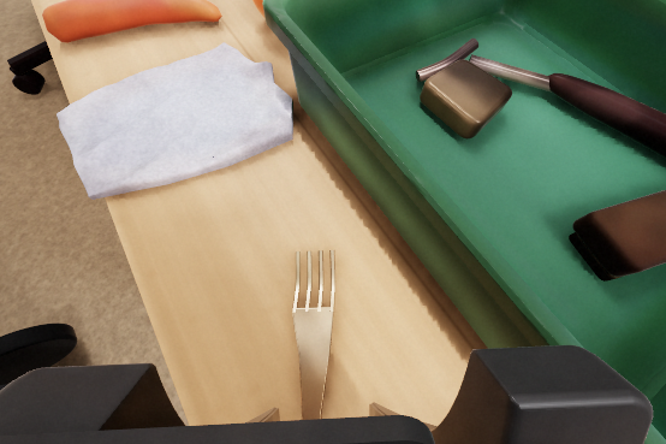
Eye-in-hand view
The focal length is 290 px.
The dark brown block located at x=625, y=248 sits 184 mm from the gripper's fingertips.
The gripper, to aim squarely at the grey cloth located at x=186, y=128, must move in the image up.
As shown by the wrist cam, the gripper reaches the metal utensil in aim by moving up.
As shown by the wrist cam, the gripper reaches point x=158, y=132 in aim by moving up.
The hand-frame displacement from the fingertips to point x=340, y=326 is 10 mm to the right, 20 mm up and 35 mm forward.
The grey cloth lies to the gripper's left.
The grey cloth lies ahead of the gripper tips, along the gripper axis, by 117 mm.
